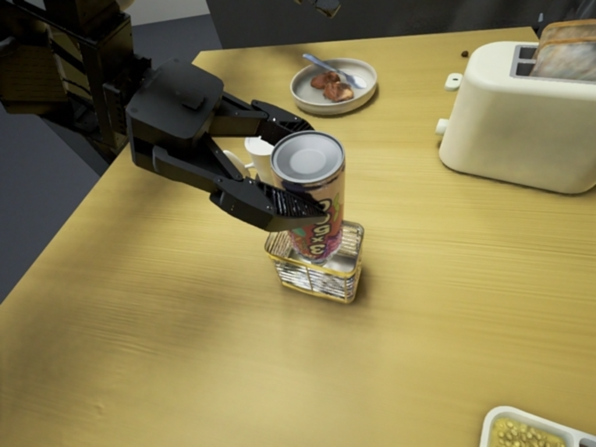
closest between the drink bottle at pixel (x=316, y=167) and the white toaster at pixel (x=529, y=139): The drink bottle.
deeper of the metal wire utensil holder at pixel (x=335, y=270) and the silver spoon at pixel (x=353, y=80): The silver spoon.
pixel (x=586, y=408) or pixel (x=376, y=2) farther away: Pixel (x=376, y=2).
pixel (x=418, y=395) camera range: 32.0 cm.
estimated depth of pixel (x=95, y=423): 35.4 cm.
